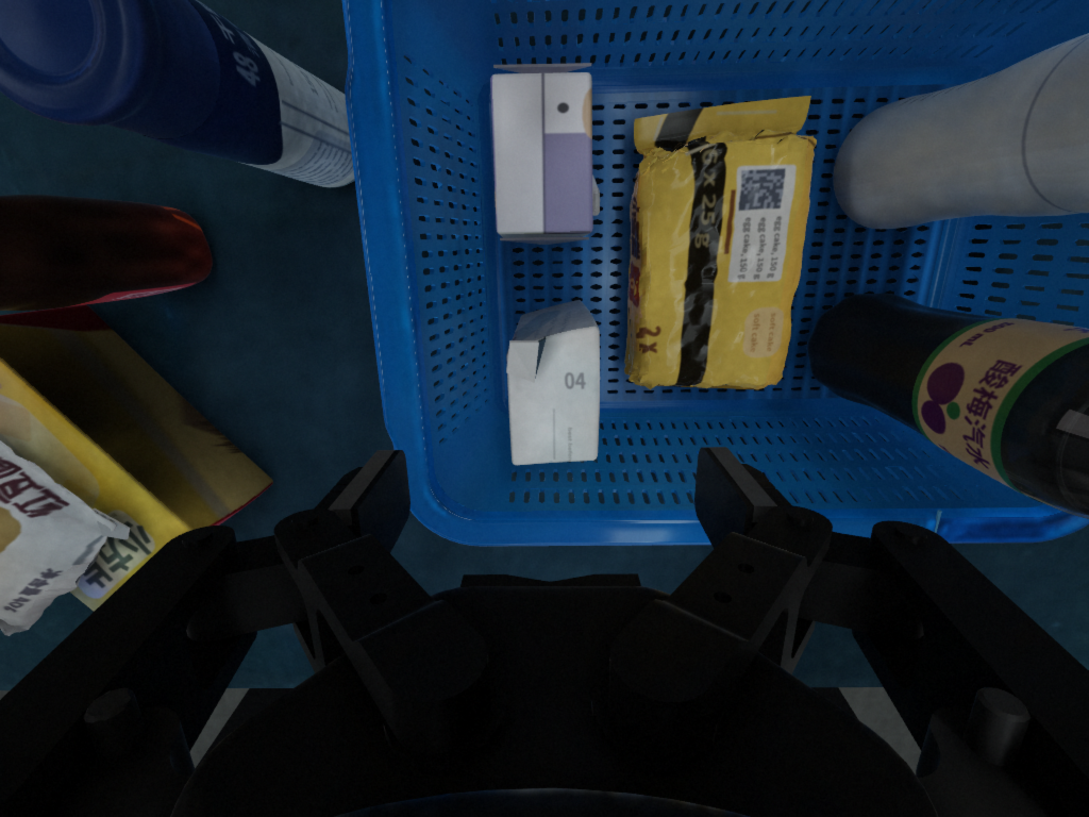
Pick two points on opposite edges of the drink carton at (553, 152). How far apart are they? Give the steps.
Real span ~ 4.1 cm
Edge pixels: (493, 155), (592, 151)
Apparent span = sqrt((592 - 493)**2 + (155 - 151)**2) = 99 px
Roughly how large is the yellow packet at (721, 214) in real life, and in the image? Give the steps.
Real span ~ 14.7 cm
Edge pixels: (715, 388), (725, 104)
Apparent span = sqrt((725 - 715)**2 + (388 - 104)**2) = 284 px
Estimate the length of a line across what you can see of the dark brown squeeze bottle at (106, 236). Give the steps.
Real span ~ 5.0 cm
Edge pixels: (106, 199), (106, 302)
Apparent span = 302 - 199 = 103 px
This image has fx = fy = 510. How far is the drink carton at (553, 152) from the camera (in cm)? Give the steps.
Distance = focal length * real span / apparent span = 510 * 4.1 / 99 = 21.1 cm
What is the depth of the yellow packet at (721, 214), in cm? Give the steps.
Distance = focal length * real span / apparent span = 510 * 14.7 / 284 = 26.4 cm
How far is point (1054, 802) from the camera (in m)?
0.06
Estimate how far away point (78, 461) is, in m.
0.28
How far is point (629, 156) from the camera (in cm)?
29.1
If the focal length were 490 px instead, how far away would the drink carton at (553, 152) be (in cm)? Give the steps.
Distance = focal length * real span / apparent span = 490 * 4.1 / 99 = 20.3 cm
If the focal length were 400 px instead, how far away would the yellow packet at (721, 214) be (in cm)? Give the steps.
Distance = focal length * real span / apparent span = 400 * 14.7 / 284 = 20.7 cm
